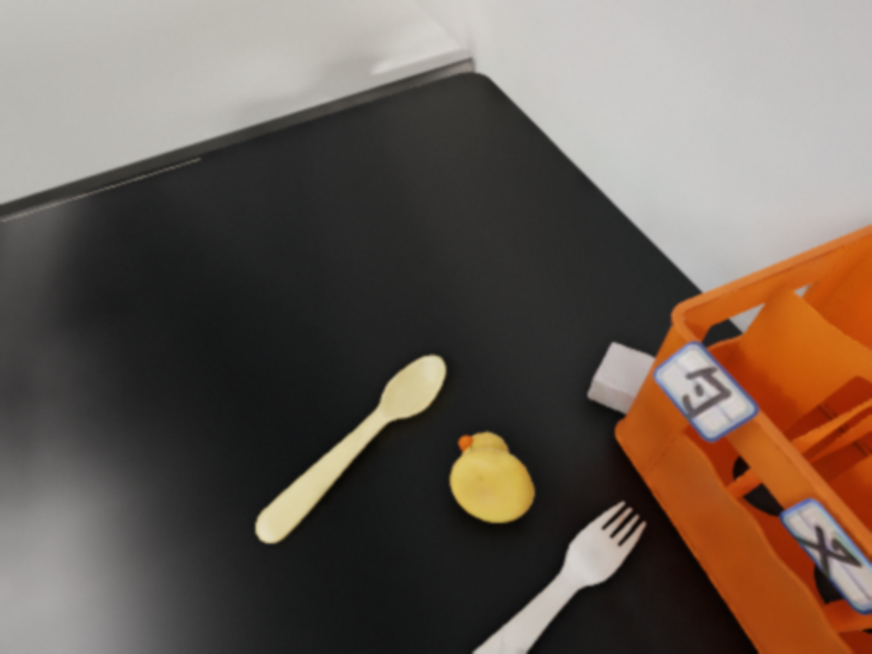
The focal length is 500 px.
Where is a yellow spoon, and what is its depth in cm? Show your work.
Pixel: (288, 513)
Edges: (262, 539), (442, 359)
Size in the image = sqrt((442 - 262)^2 + (539 - 359)^2) = 255 px
True size ≈ 15.9 cm
Depth = focal length * true size / size in the image = 500 * 15.9 / 255 = 31.2 cm
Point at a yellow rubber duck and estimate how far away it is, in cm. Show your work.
Pixel: (486, 486)
Edges: (459, 503), (514, 457)
Size in the image = sqrt((514 - 459)^2 + (503 - 457)^2) = 72 px
True size ≈ 4.3 cm
Depth = focal length * true size / size in the image = 500 * 4.3 / 72 = 29.9 cm
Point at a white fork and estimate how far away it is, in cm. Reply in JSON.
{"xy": [596, 561], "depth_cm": 26.9}
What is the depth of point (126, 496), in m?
0.325
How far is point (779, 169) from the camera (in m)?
0.286
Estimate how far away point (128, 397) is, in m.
0.368
